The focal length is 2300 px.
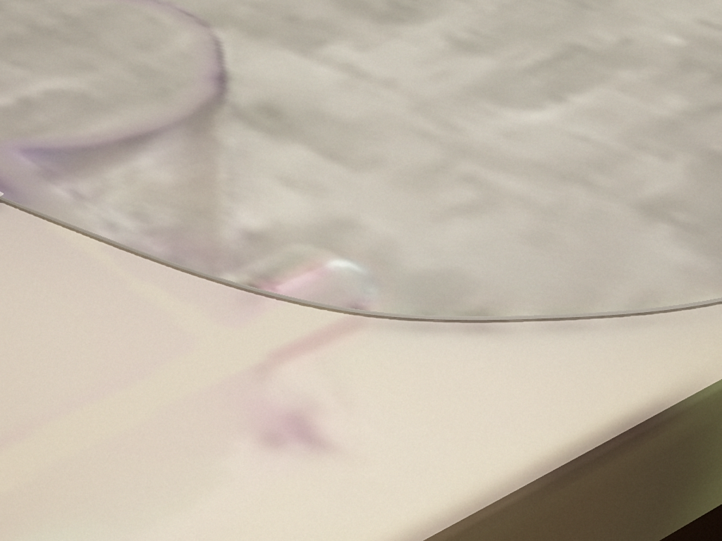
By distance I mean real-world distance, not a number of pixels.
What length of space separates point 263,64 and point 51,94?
5.3 cm

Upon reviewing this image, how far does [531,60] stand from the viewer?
0.57 metres

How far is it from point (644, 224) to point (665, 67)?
0.08 m

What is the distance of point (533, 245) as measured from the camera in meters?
0.49

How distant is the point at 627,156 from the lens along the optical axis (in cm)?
52.8

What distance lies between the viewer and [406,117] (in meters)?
0.54

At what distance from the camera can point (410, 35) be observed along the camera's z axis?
0.58 m

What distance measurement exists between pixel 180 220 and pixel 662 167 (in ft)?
0.36

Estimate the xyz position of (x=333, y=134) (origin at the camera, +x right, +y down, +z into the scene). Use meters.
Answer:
(-0.006, -0.032, 0.536)

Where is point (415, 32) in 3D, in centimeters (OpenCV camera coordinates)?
(1.4, -6.1, 58.6)

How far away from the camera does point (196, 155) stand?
0.53 meters

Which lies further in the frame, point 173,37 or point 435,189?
point 173,37

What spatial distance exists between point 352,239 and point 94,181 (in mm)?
63

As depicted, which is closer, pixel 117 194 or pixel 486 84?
pixel 117 194

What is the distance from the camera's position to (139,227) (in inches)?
19.56

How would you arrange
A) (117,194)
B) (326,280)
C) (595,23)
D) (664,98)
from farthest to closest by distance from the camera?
(595,23) > (664,98) > (117,194) > (326,280)

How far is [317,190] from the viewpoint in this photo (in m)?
0.51

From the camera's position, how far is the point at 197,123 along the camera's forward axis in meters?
0.54

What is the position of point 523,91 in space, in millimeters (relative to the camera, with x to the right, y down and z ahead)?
(39, -43, 557)

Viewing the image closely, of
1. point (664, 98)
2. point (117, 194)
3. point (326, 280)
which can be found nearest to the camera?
point (326, 280)

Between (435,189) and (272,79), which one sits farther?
(272,79)

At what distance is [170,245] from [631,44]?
0.15m

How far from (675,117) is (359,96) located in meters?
0.08
